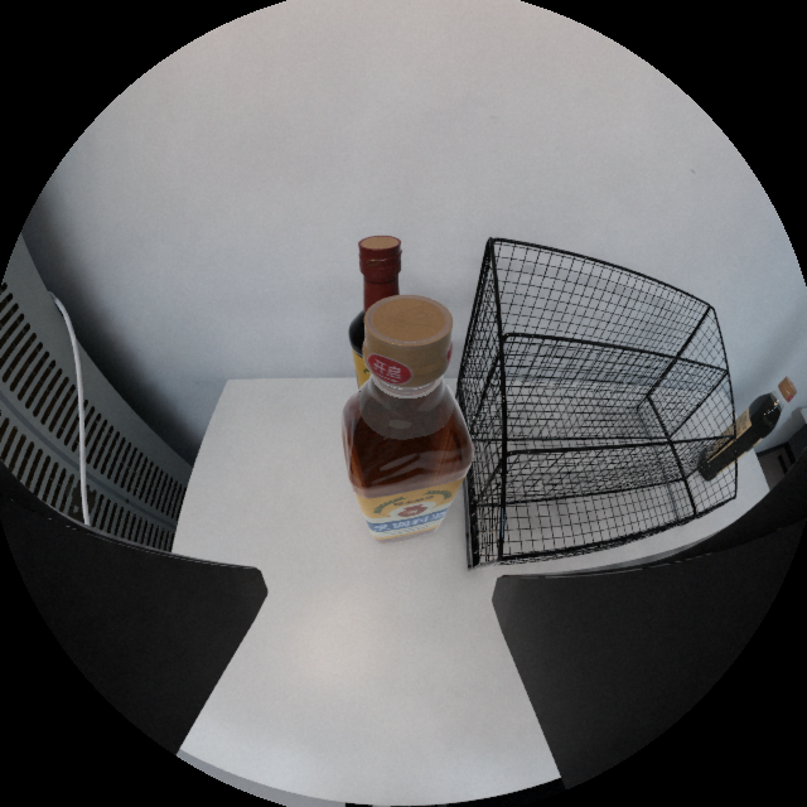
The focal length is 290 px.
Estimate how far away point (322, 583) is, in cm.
25.8
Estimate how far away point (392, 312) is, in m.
0.105
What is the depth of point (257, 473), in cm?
33.4
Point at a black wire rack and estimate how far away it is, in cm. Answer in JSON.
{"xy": [468, 528], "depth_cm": 29.6}
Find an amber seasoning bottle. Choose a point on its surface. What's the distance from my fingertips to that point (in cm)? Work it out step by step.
Where the fingertips would meet: pixel (375, 593), depth ≈ 7.5 cm
Amber seasoning bottle: pixel (421, 433), depth ≈ 12.7 cm
Ahead = object depth − fingertip depth = 12.7 − 7.5 = 5.2 cm
Right of the fingertips ≈ 1.7 cm
Down from the fingertips ≈ -4.5 cm
Straight-line distance = √(ahead² + right² + down²) = √(5.2² + 1.7² + (-4.5)²) = 7.1 cm
